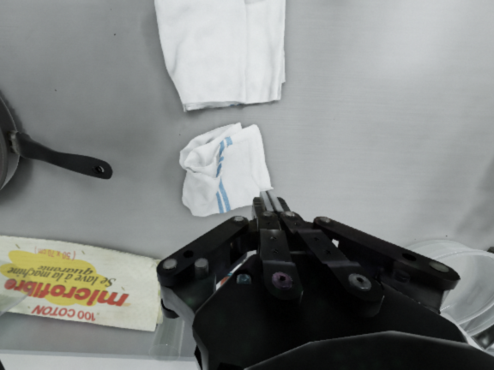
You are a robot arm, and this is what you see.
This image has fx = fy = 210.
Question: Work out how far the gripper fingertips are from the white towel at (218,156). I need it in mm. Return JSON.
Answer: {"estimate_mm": 204}

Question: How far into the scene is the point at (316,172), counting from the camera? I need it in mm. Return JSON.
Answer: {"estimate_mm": 414}

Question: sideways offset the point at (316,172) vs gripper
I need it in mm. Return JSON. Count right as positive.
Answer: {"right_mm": 149}

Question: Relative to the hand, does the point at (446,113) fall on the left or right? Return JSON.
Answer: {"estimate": "right"}

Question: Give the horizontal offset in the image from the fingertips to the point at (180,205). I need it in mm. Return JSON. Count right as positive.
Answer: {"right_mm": -132}

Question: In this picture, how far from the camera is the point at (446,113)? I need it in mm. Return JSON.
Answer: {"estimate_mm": 365}

